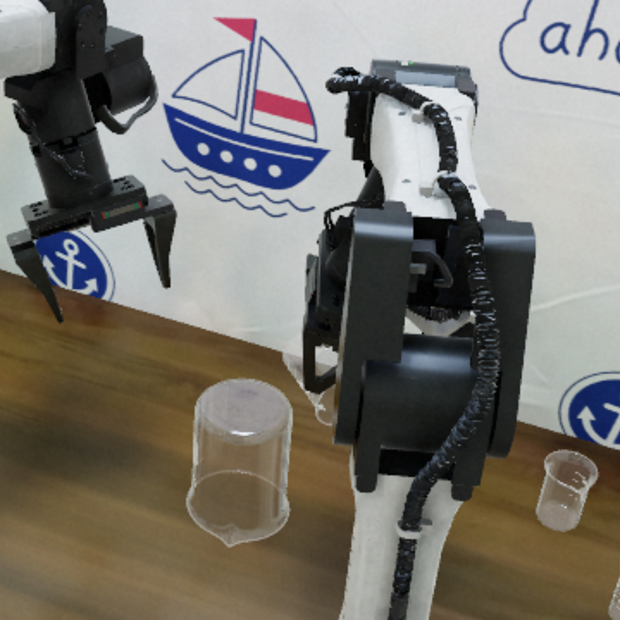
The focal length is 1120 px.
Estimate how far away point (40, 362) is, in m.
1.223
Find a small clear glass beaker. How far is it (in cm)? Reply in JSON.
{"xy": [576, 484], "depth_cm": 107.5}
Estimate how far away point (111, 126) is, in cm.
94.6
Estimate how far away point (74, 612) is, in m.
0.948
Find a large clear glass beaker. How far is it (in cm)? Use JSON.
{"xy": [257, 500], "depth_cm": 100.5}
